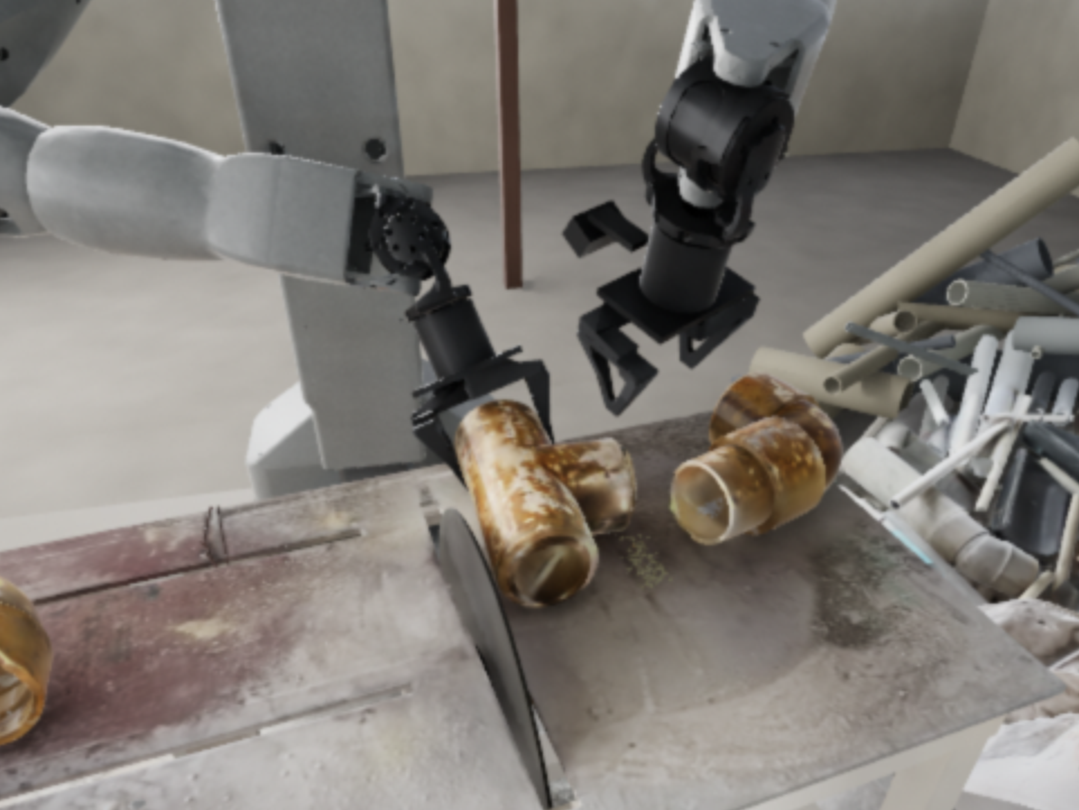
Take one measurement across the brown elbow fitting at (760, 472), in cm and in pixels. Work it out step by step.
Physical span: about 10.7 cm
Edges: (711, 442), (816, 506)
Span in the image = sqrt((816 - 711)^2 + (506 - 442)^2) = 123 px
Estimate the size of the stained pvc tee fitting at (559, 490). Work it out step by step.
Physical span: about 13.4 cm
Edges: (478, 517), (632, 468)
Span in the image = sqrt((632 - 478)^2 + (517 - 468)^2) = 162 px
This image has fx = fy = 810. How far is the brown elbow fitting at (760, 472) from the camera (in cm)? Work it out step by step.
Distance from the camera = focal length * physical span / span in the image = 810 * 10.7 / 123 = 70.5 cm
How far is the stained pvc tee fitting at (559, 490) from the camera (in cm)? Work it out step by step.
Distance from the camera = focal length * physical span / span in the image = 810 * 13.4 / 162 = 67.0 cm
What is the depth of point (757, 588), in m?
0.674
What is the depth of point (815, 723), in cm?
56.2
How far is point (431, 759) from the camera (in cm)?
53.6
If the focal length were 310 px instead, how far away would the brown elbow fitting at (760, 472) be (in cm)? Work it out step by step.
Distance from the camera = focal length * physical span / span in the image = 310 * 10.7 / 123 = 27.0 cm
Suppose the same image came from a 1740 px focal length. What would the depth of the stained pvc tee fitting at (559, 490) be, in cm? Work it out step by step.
Distance from the camera = focal length * physical span / span in the image = 1740 * 13.4 / 162 = 143.9 cm
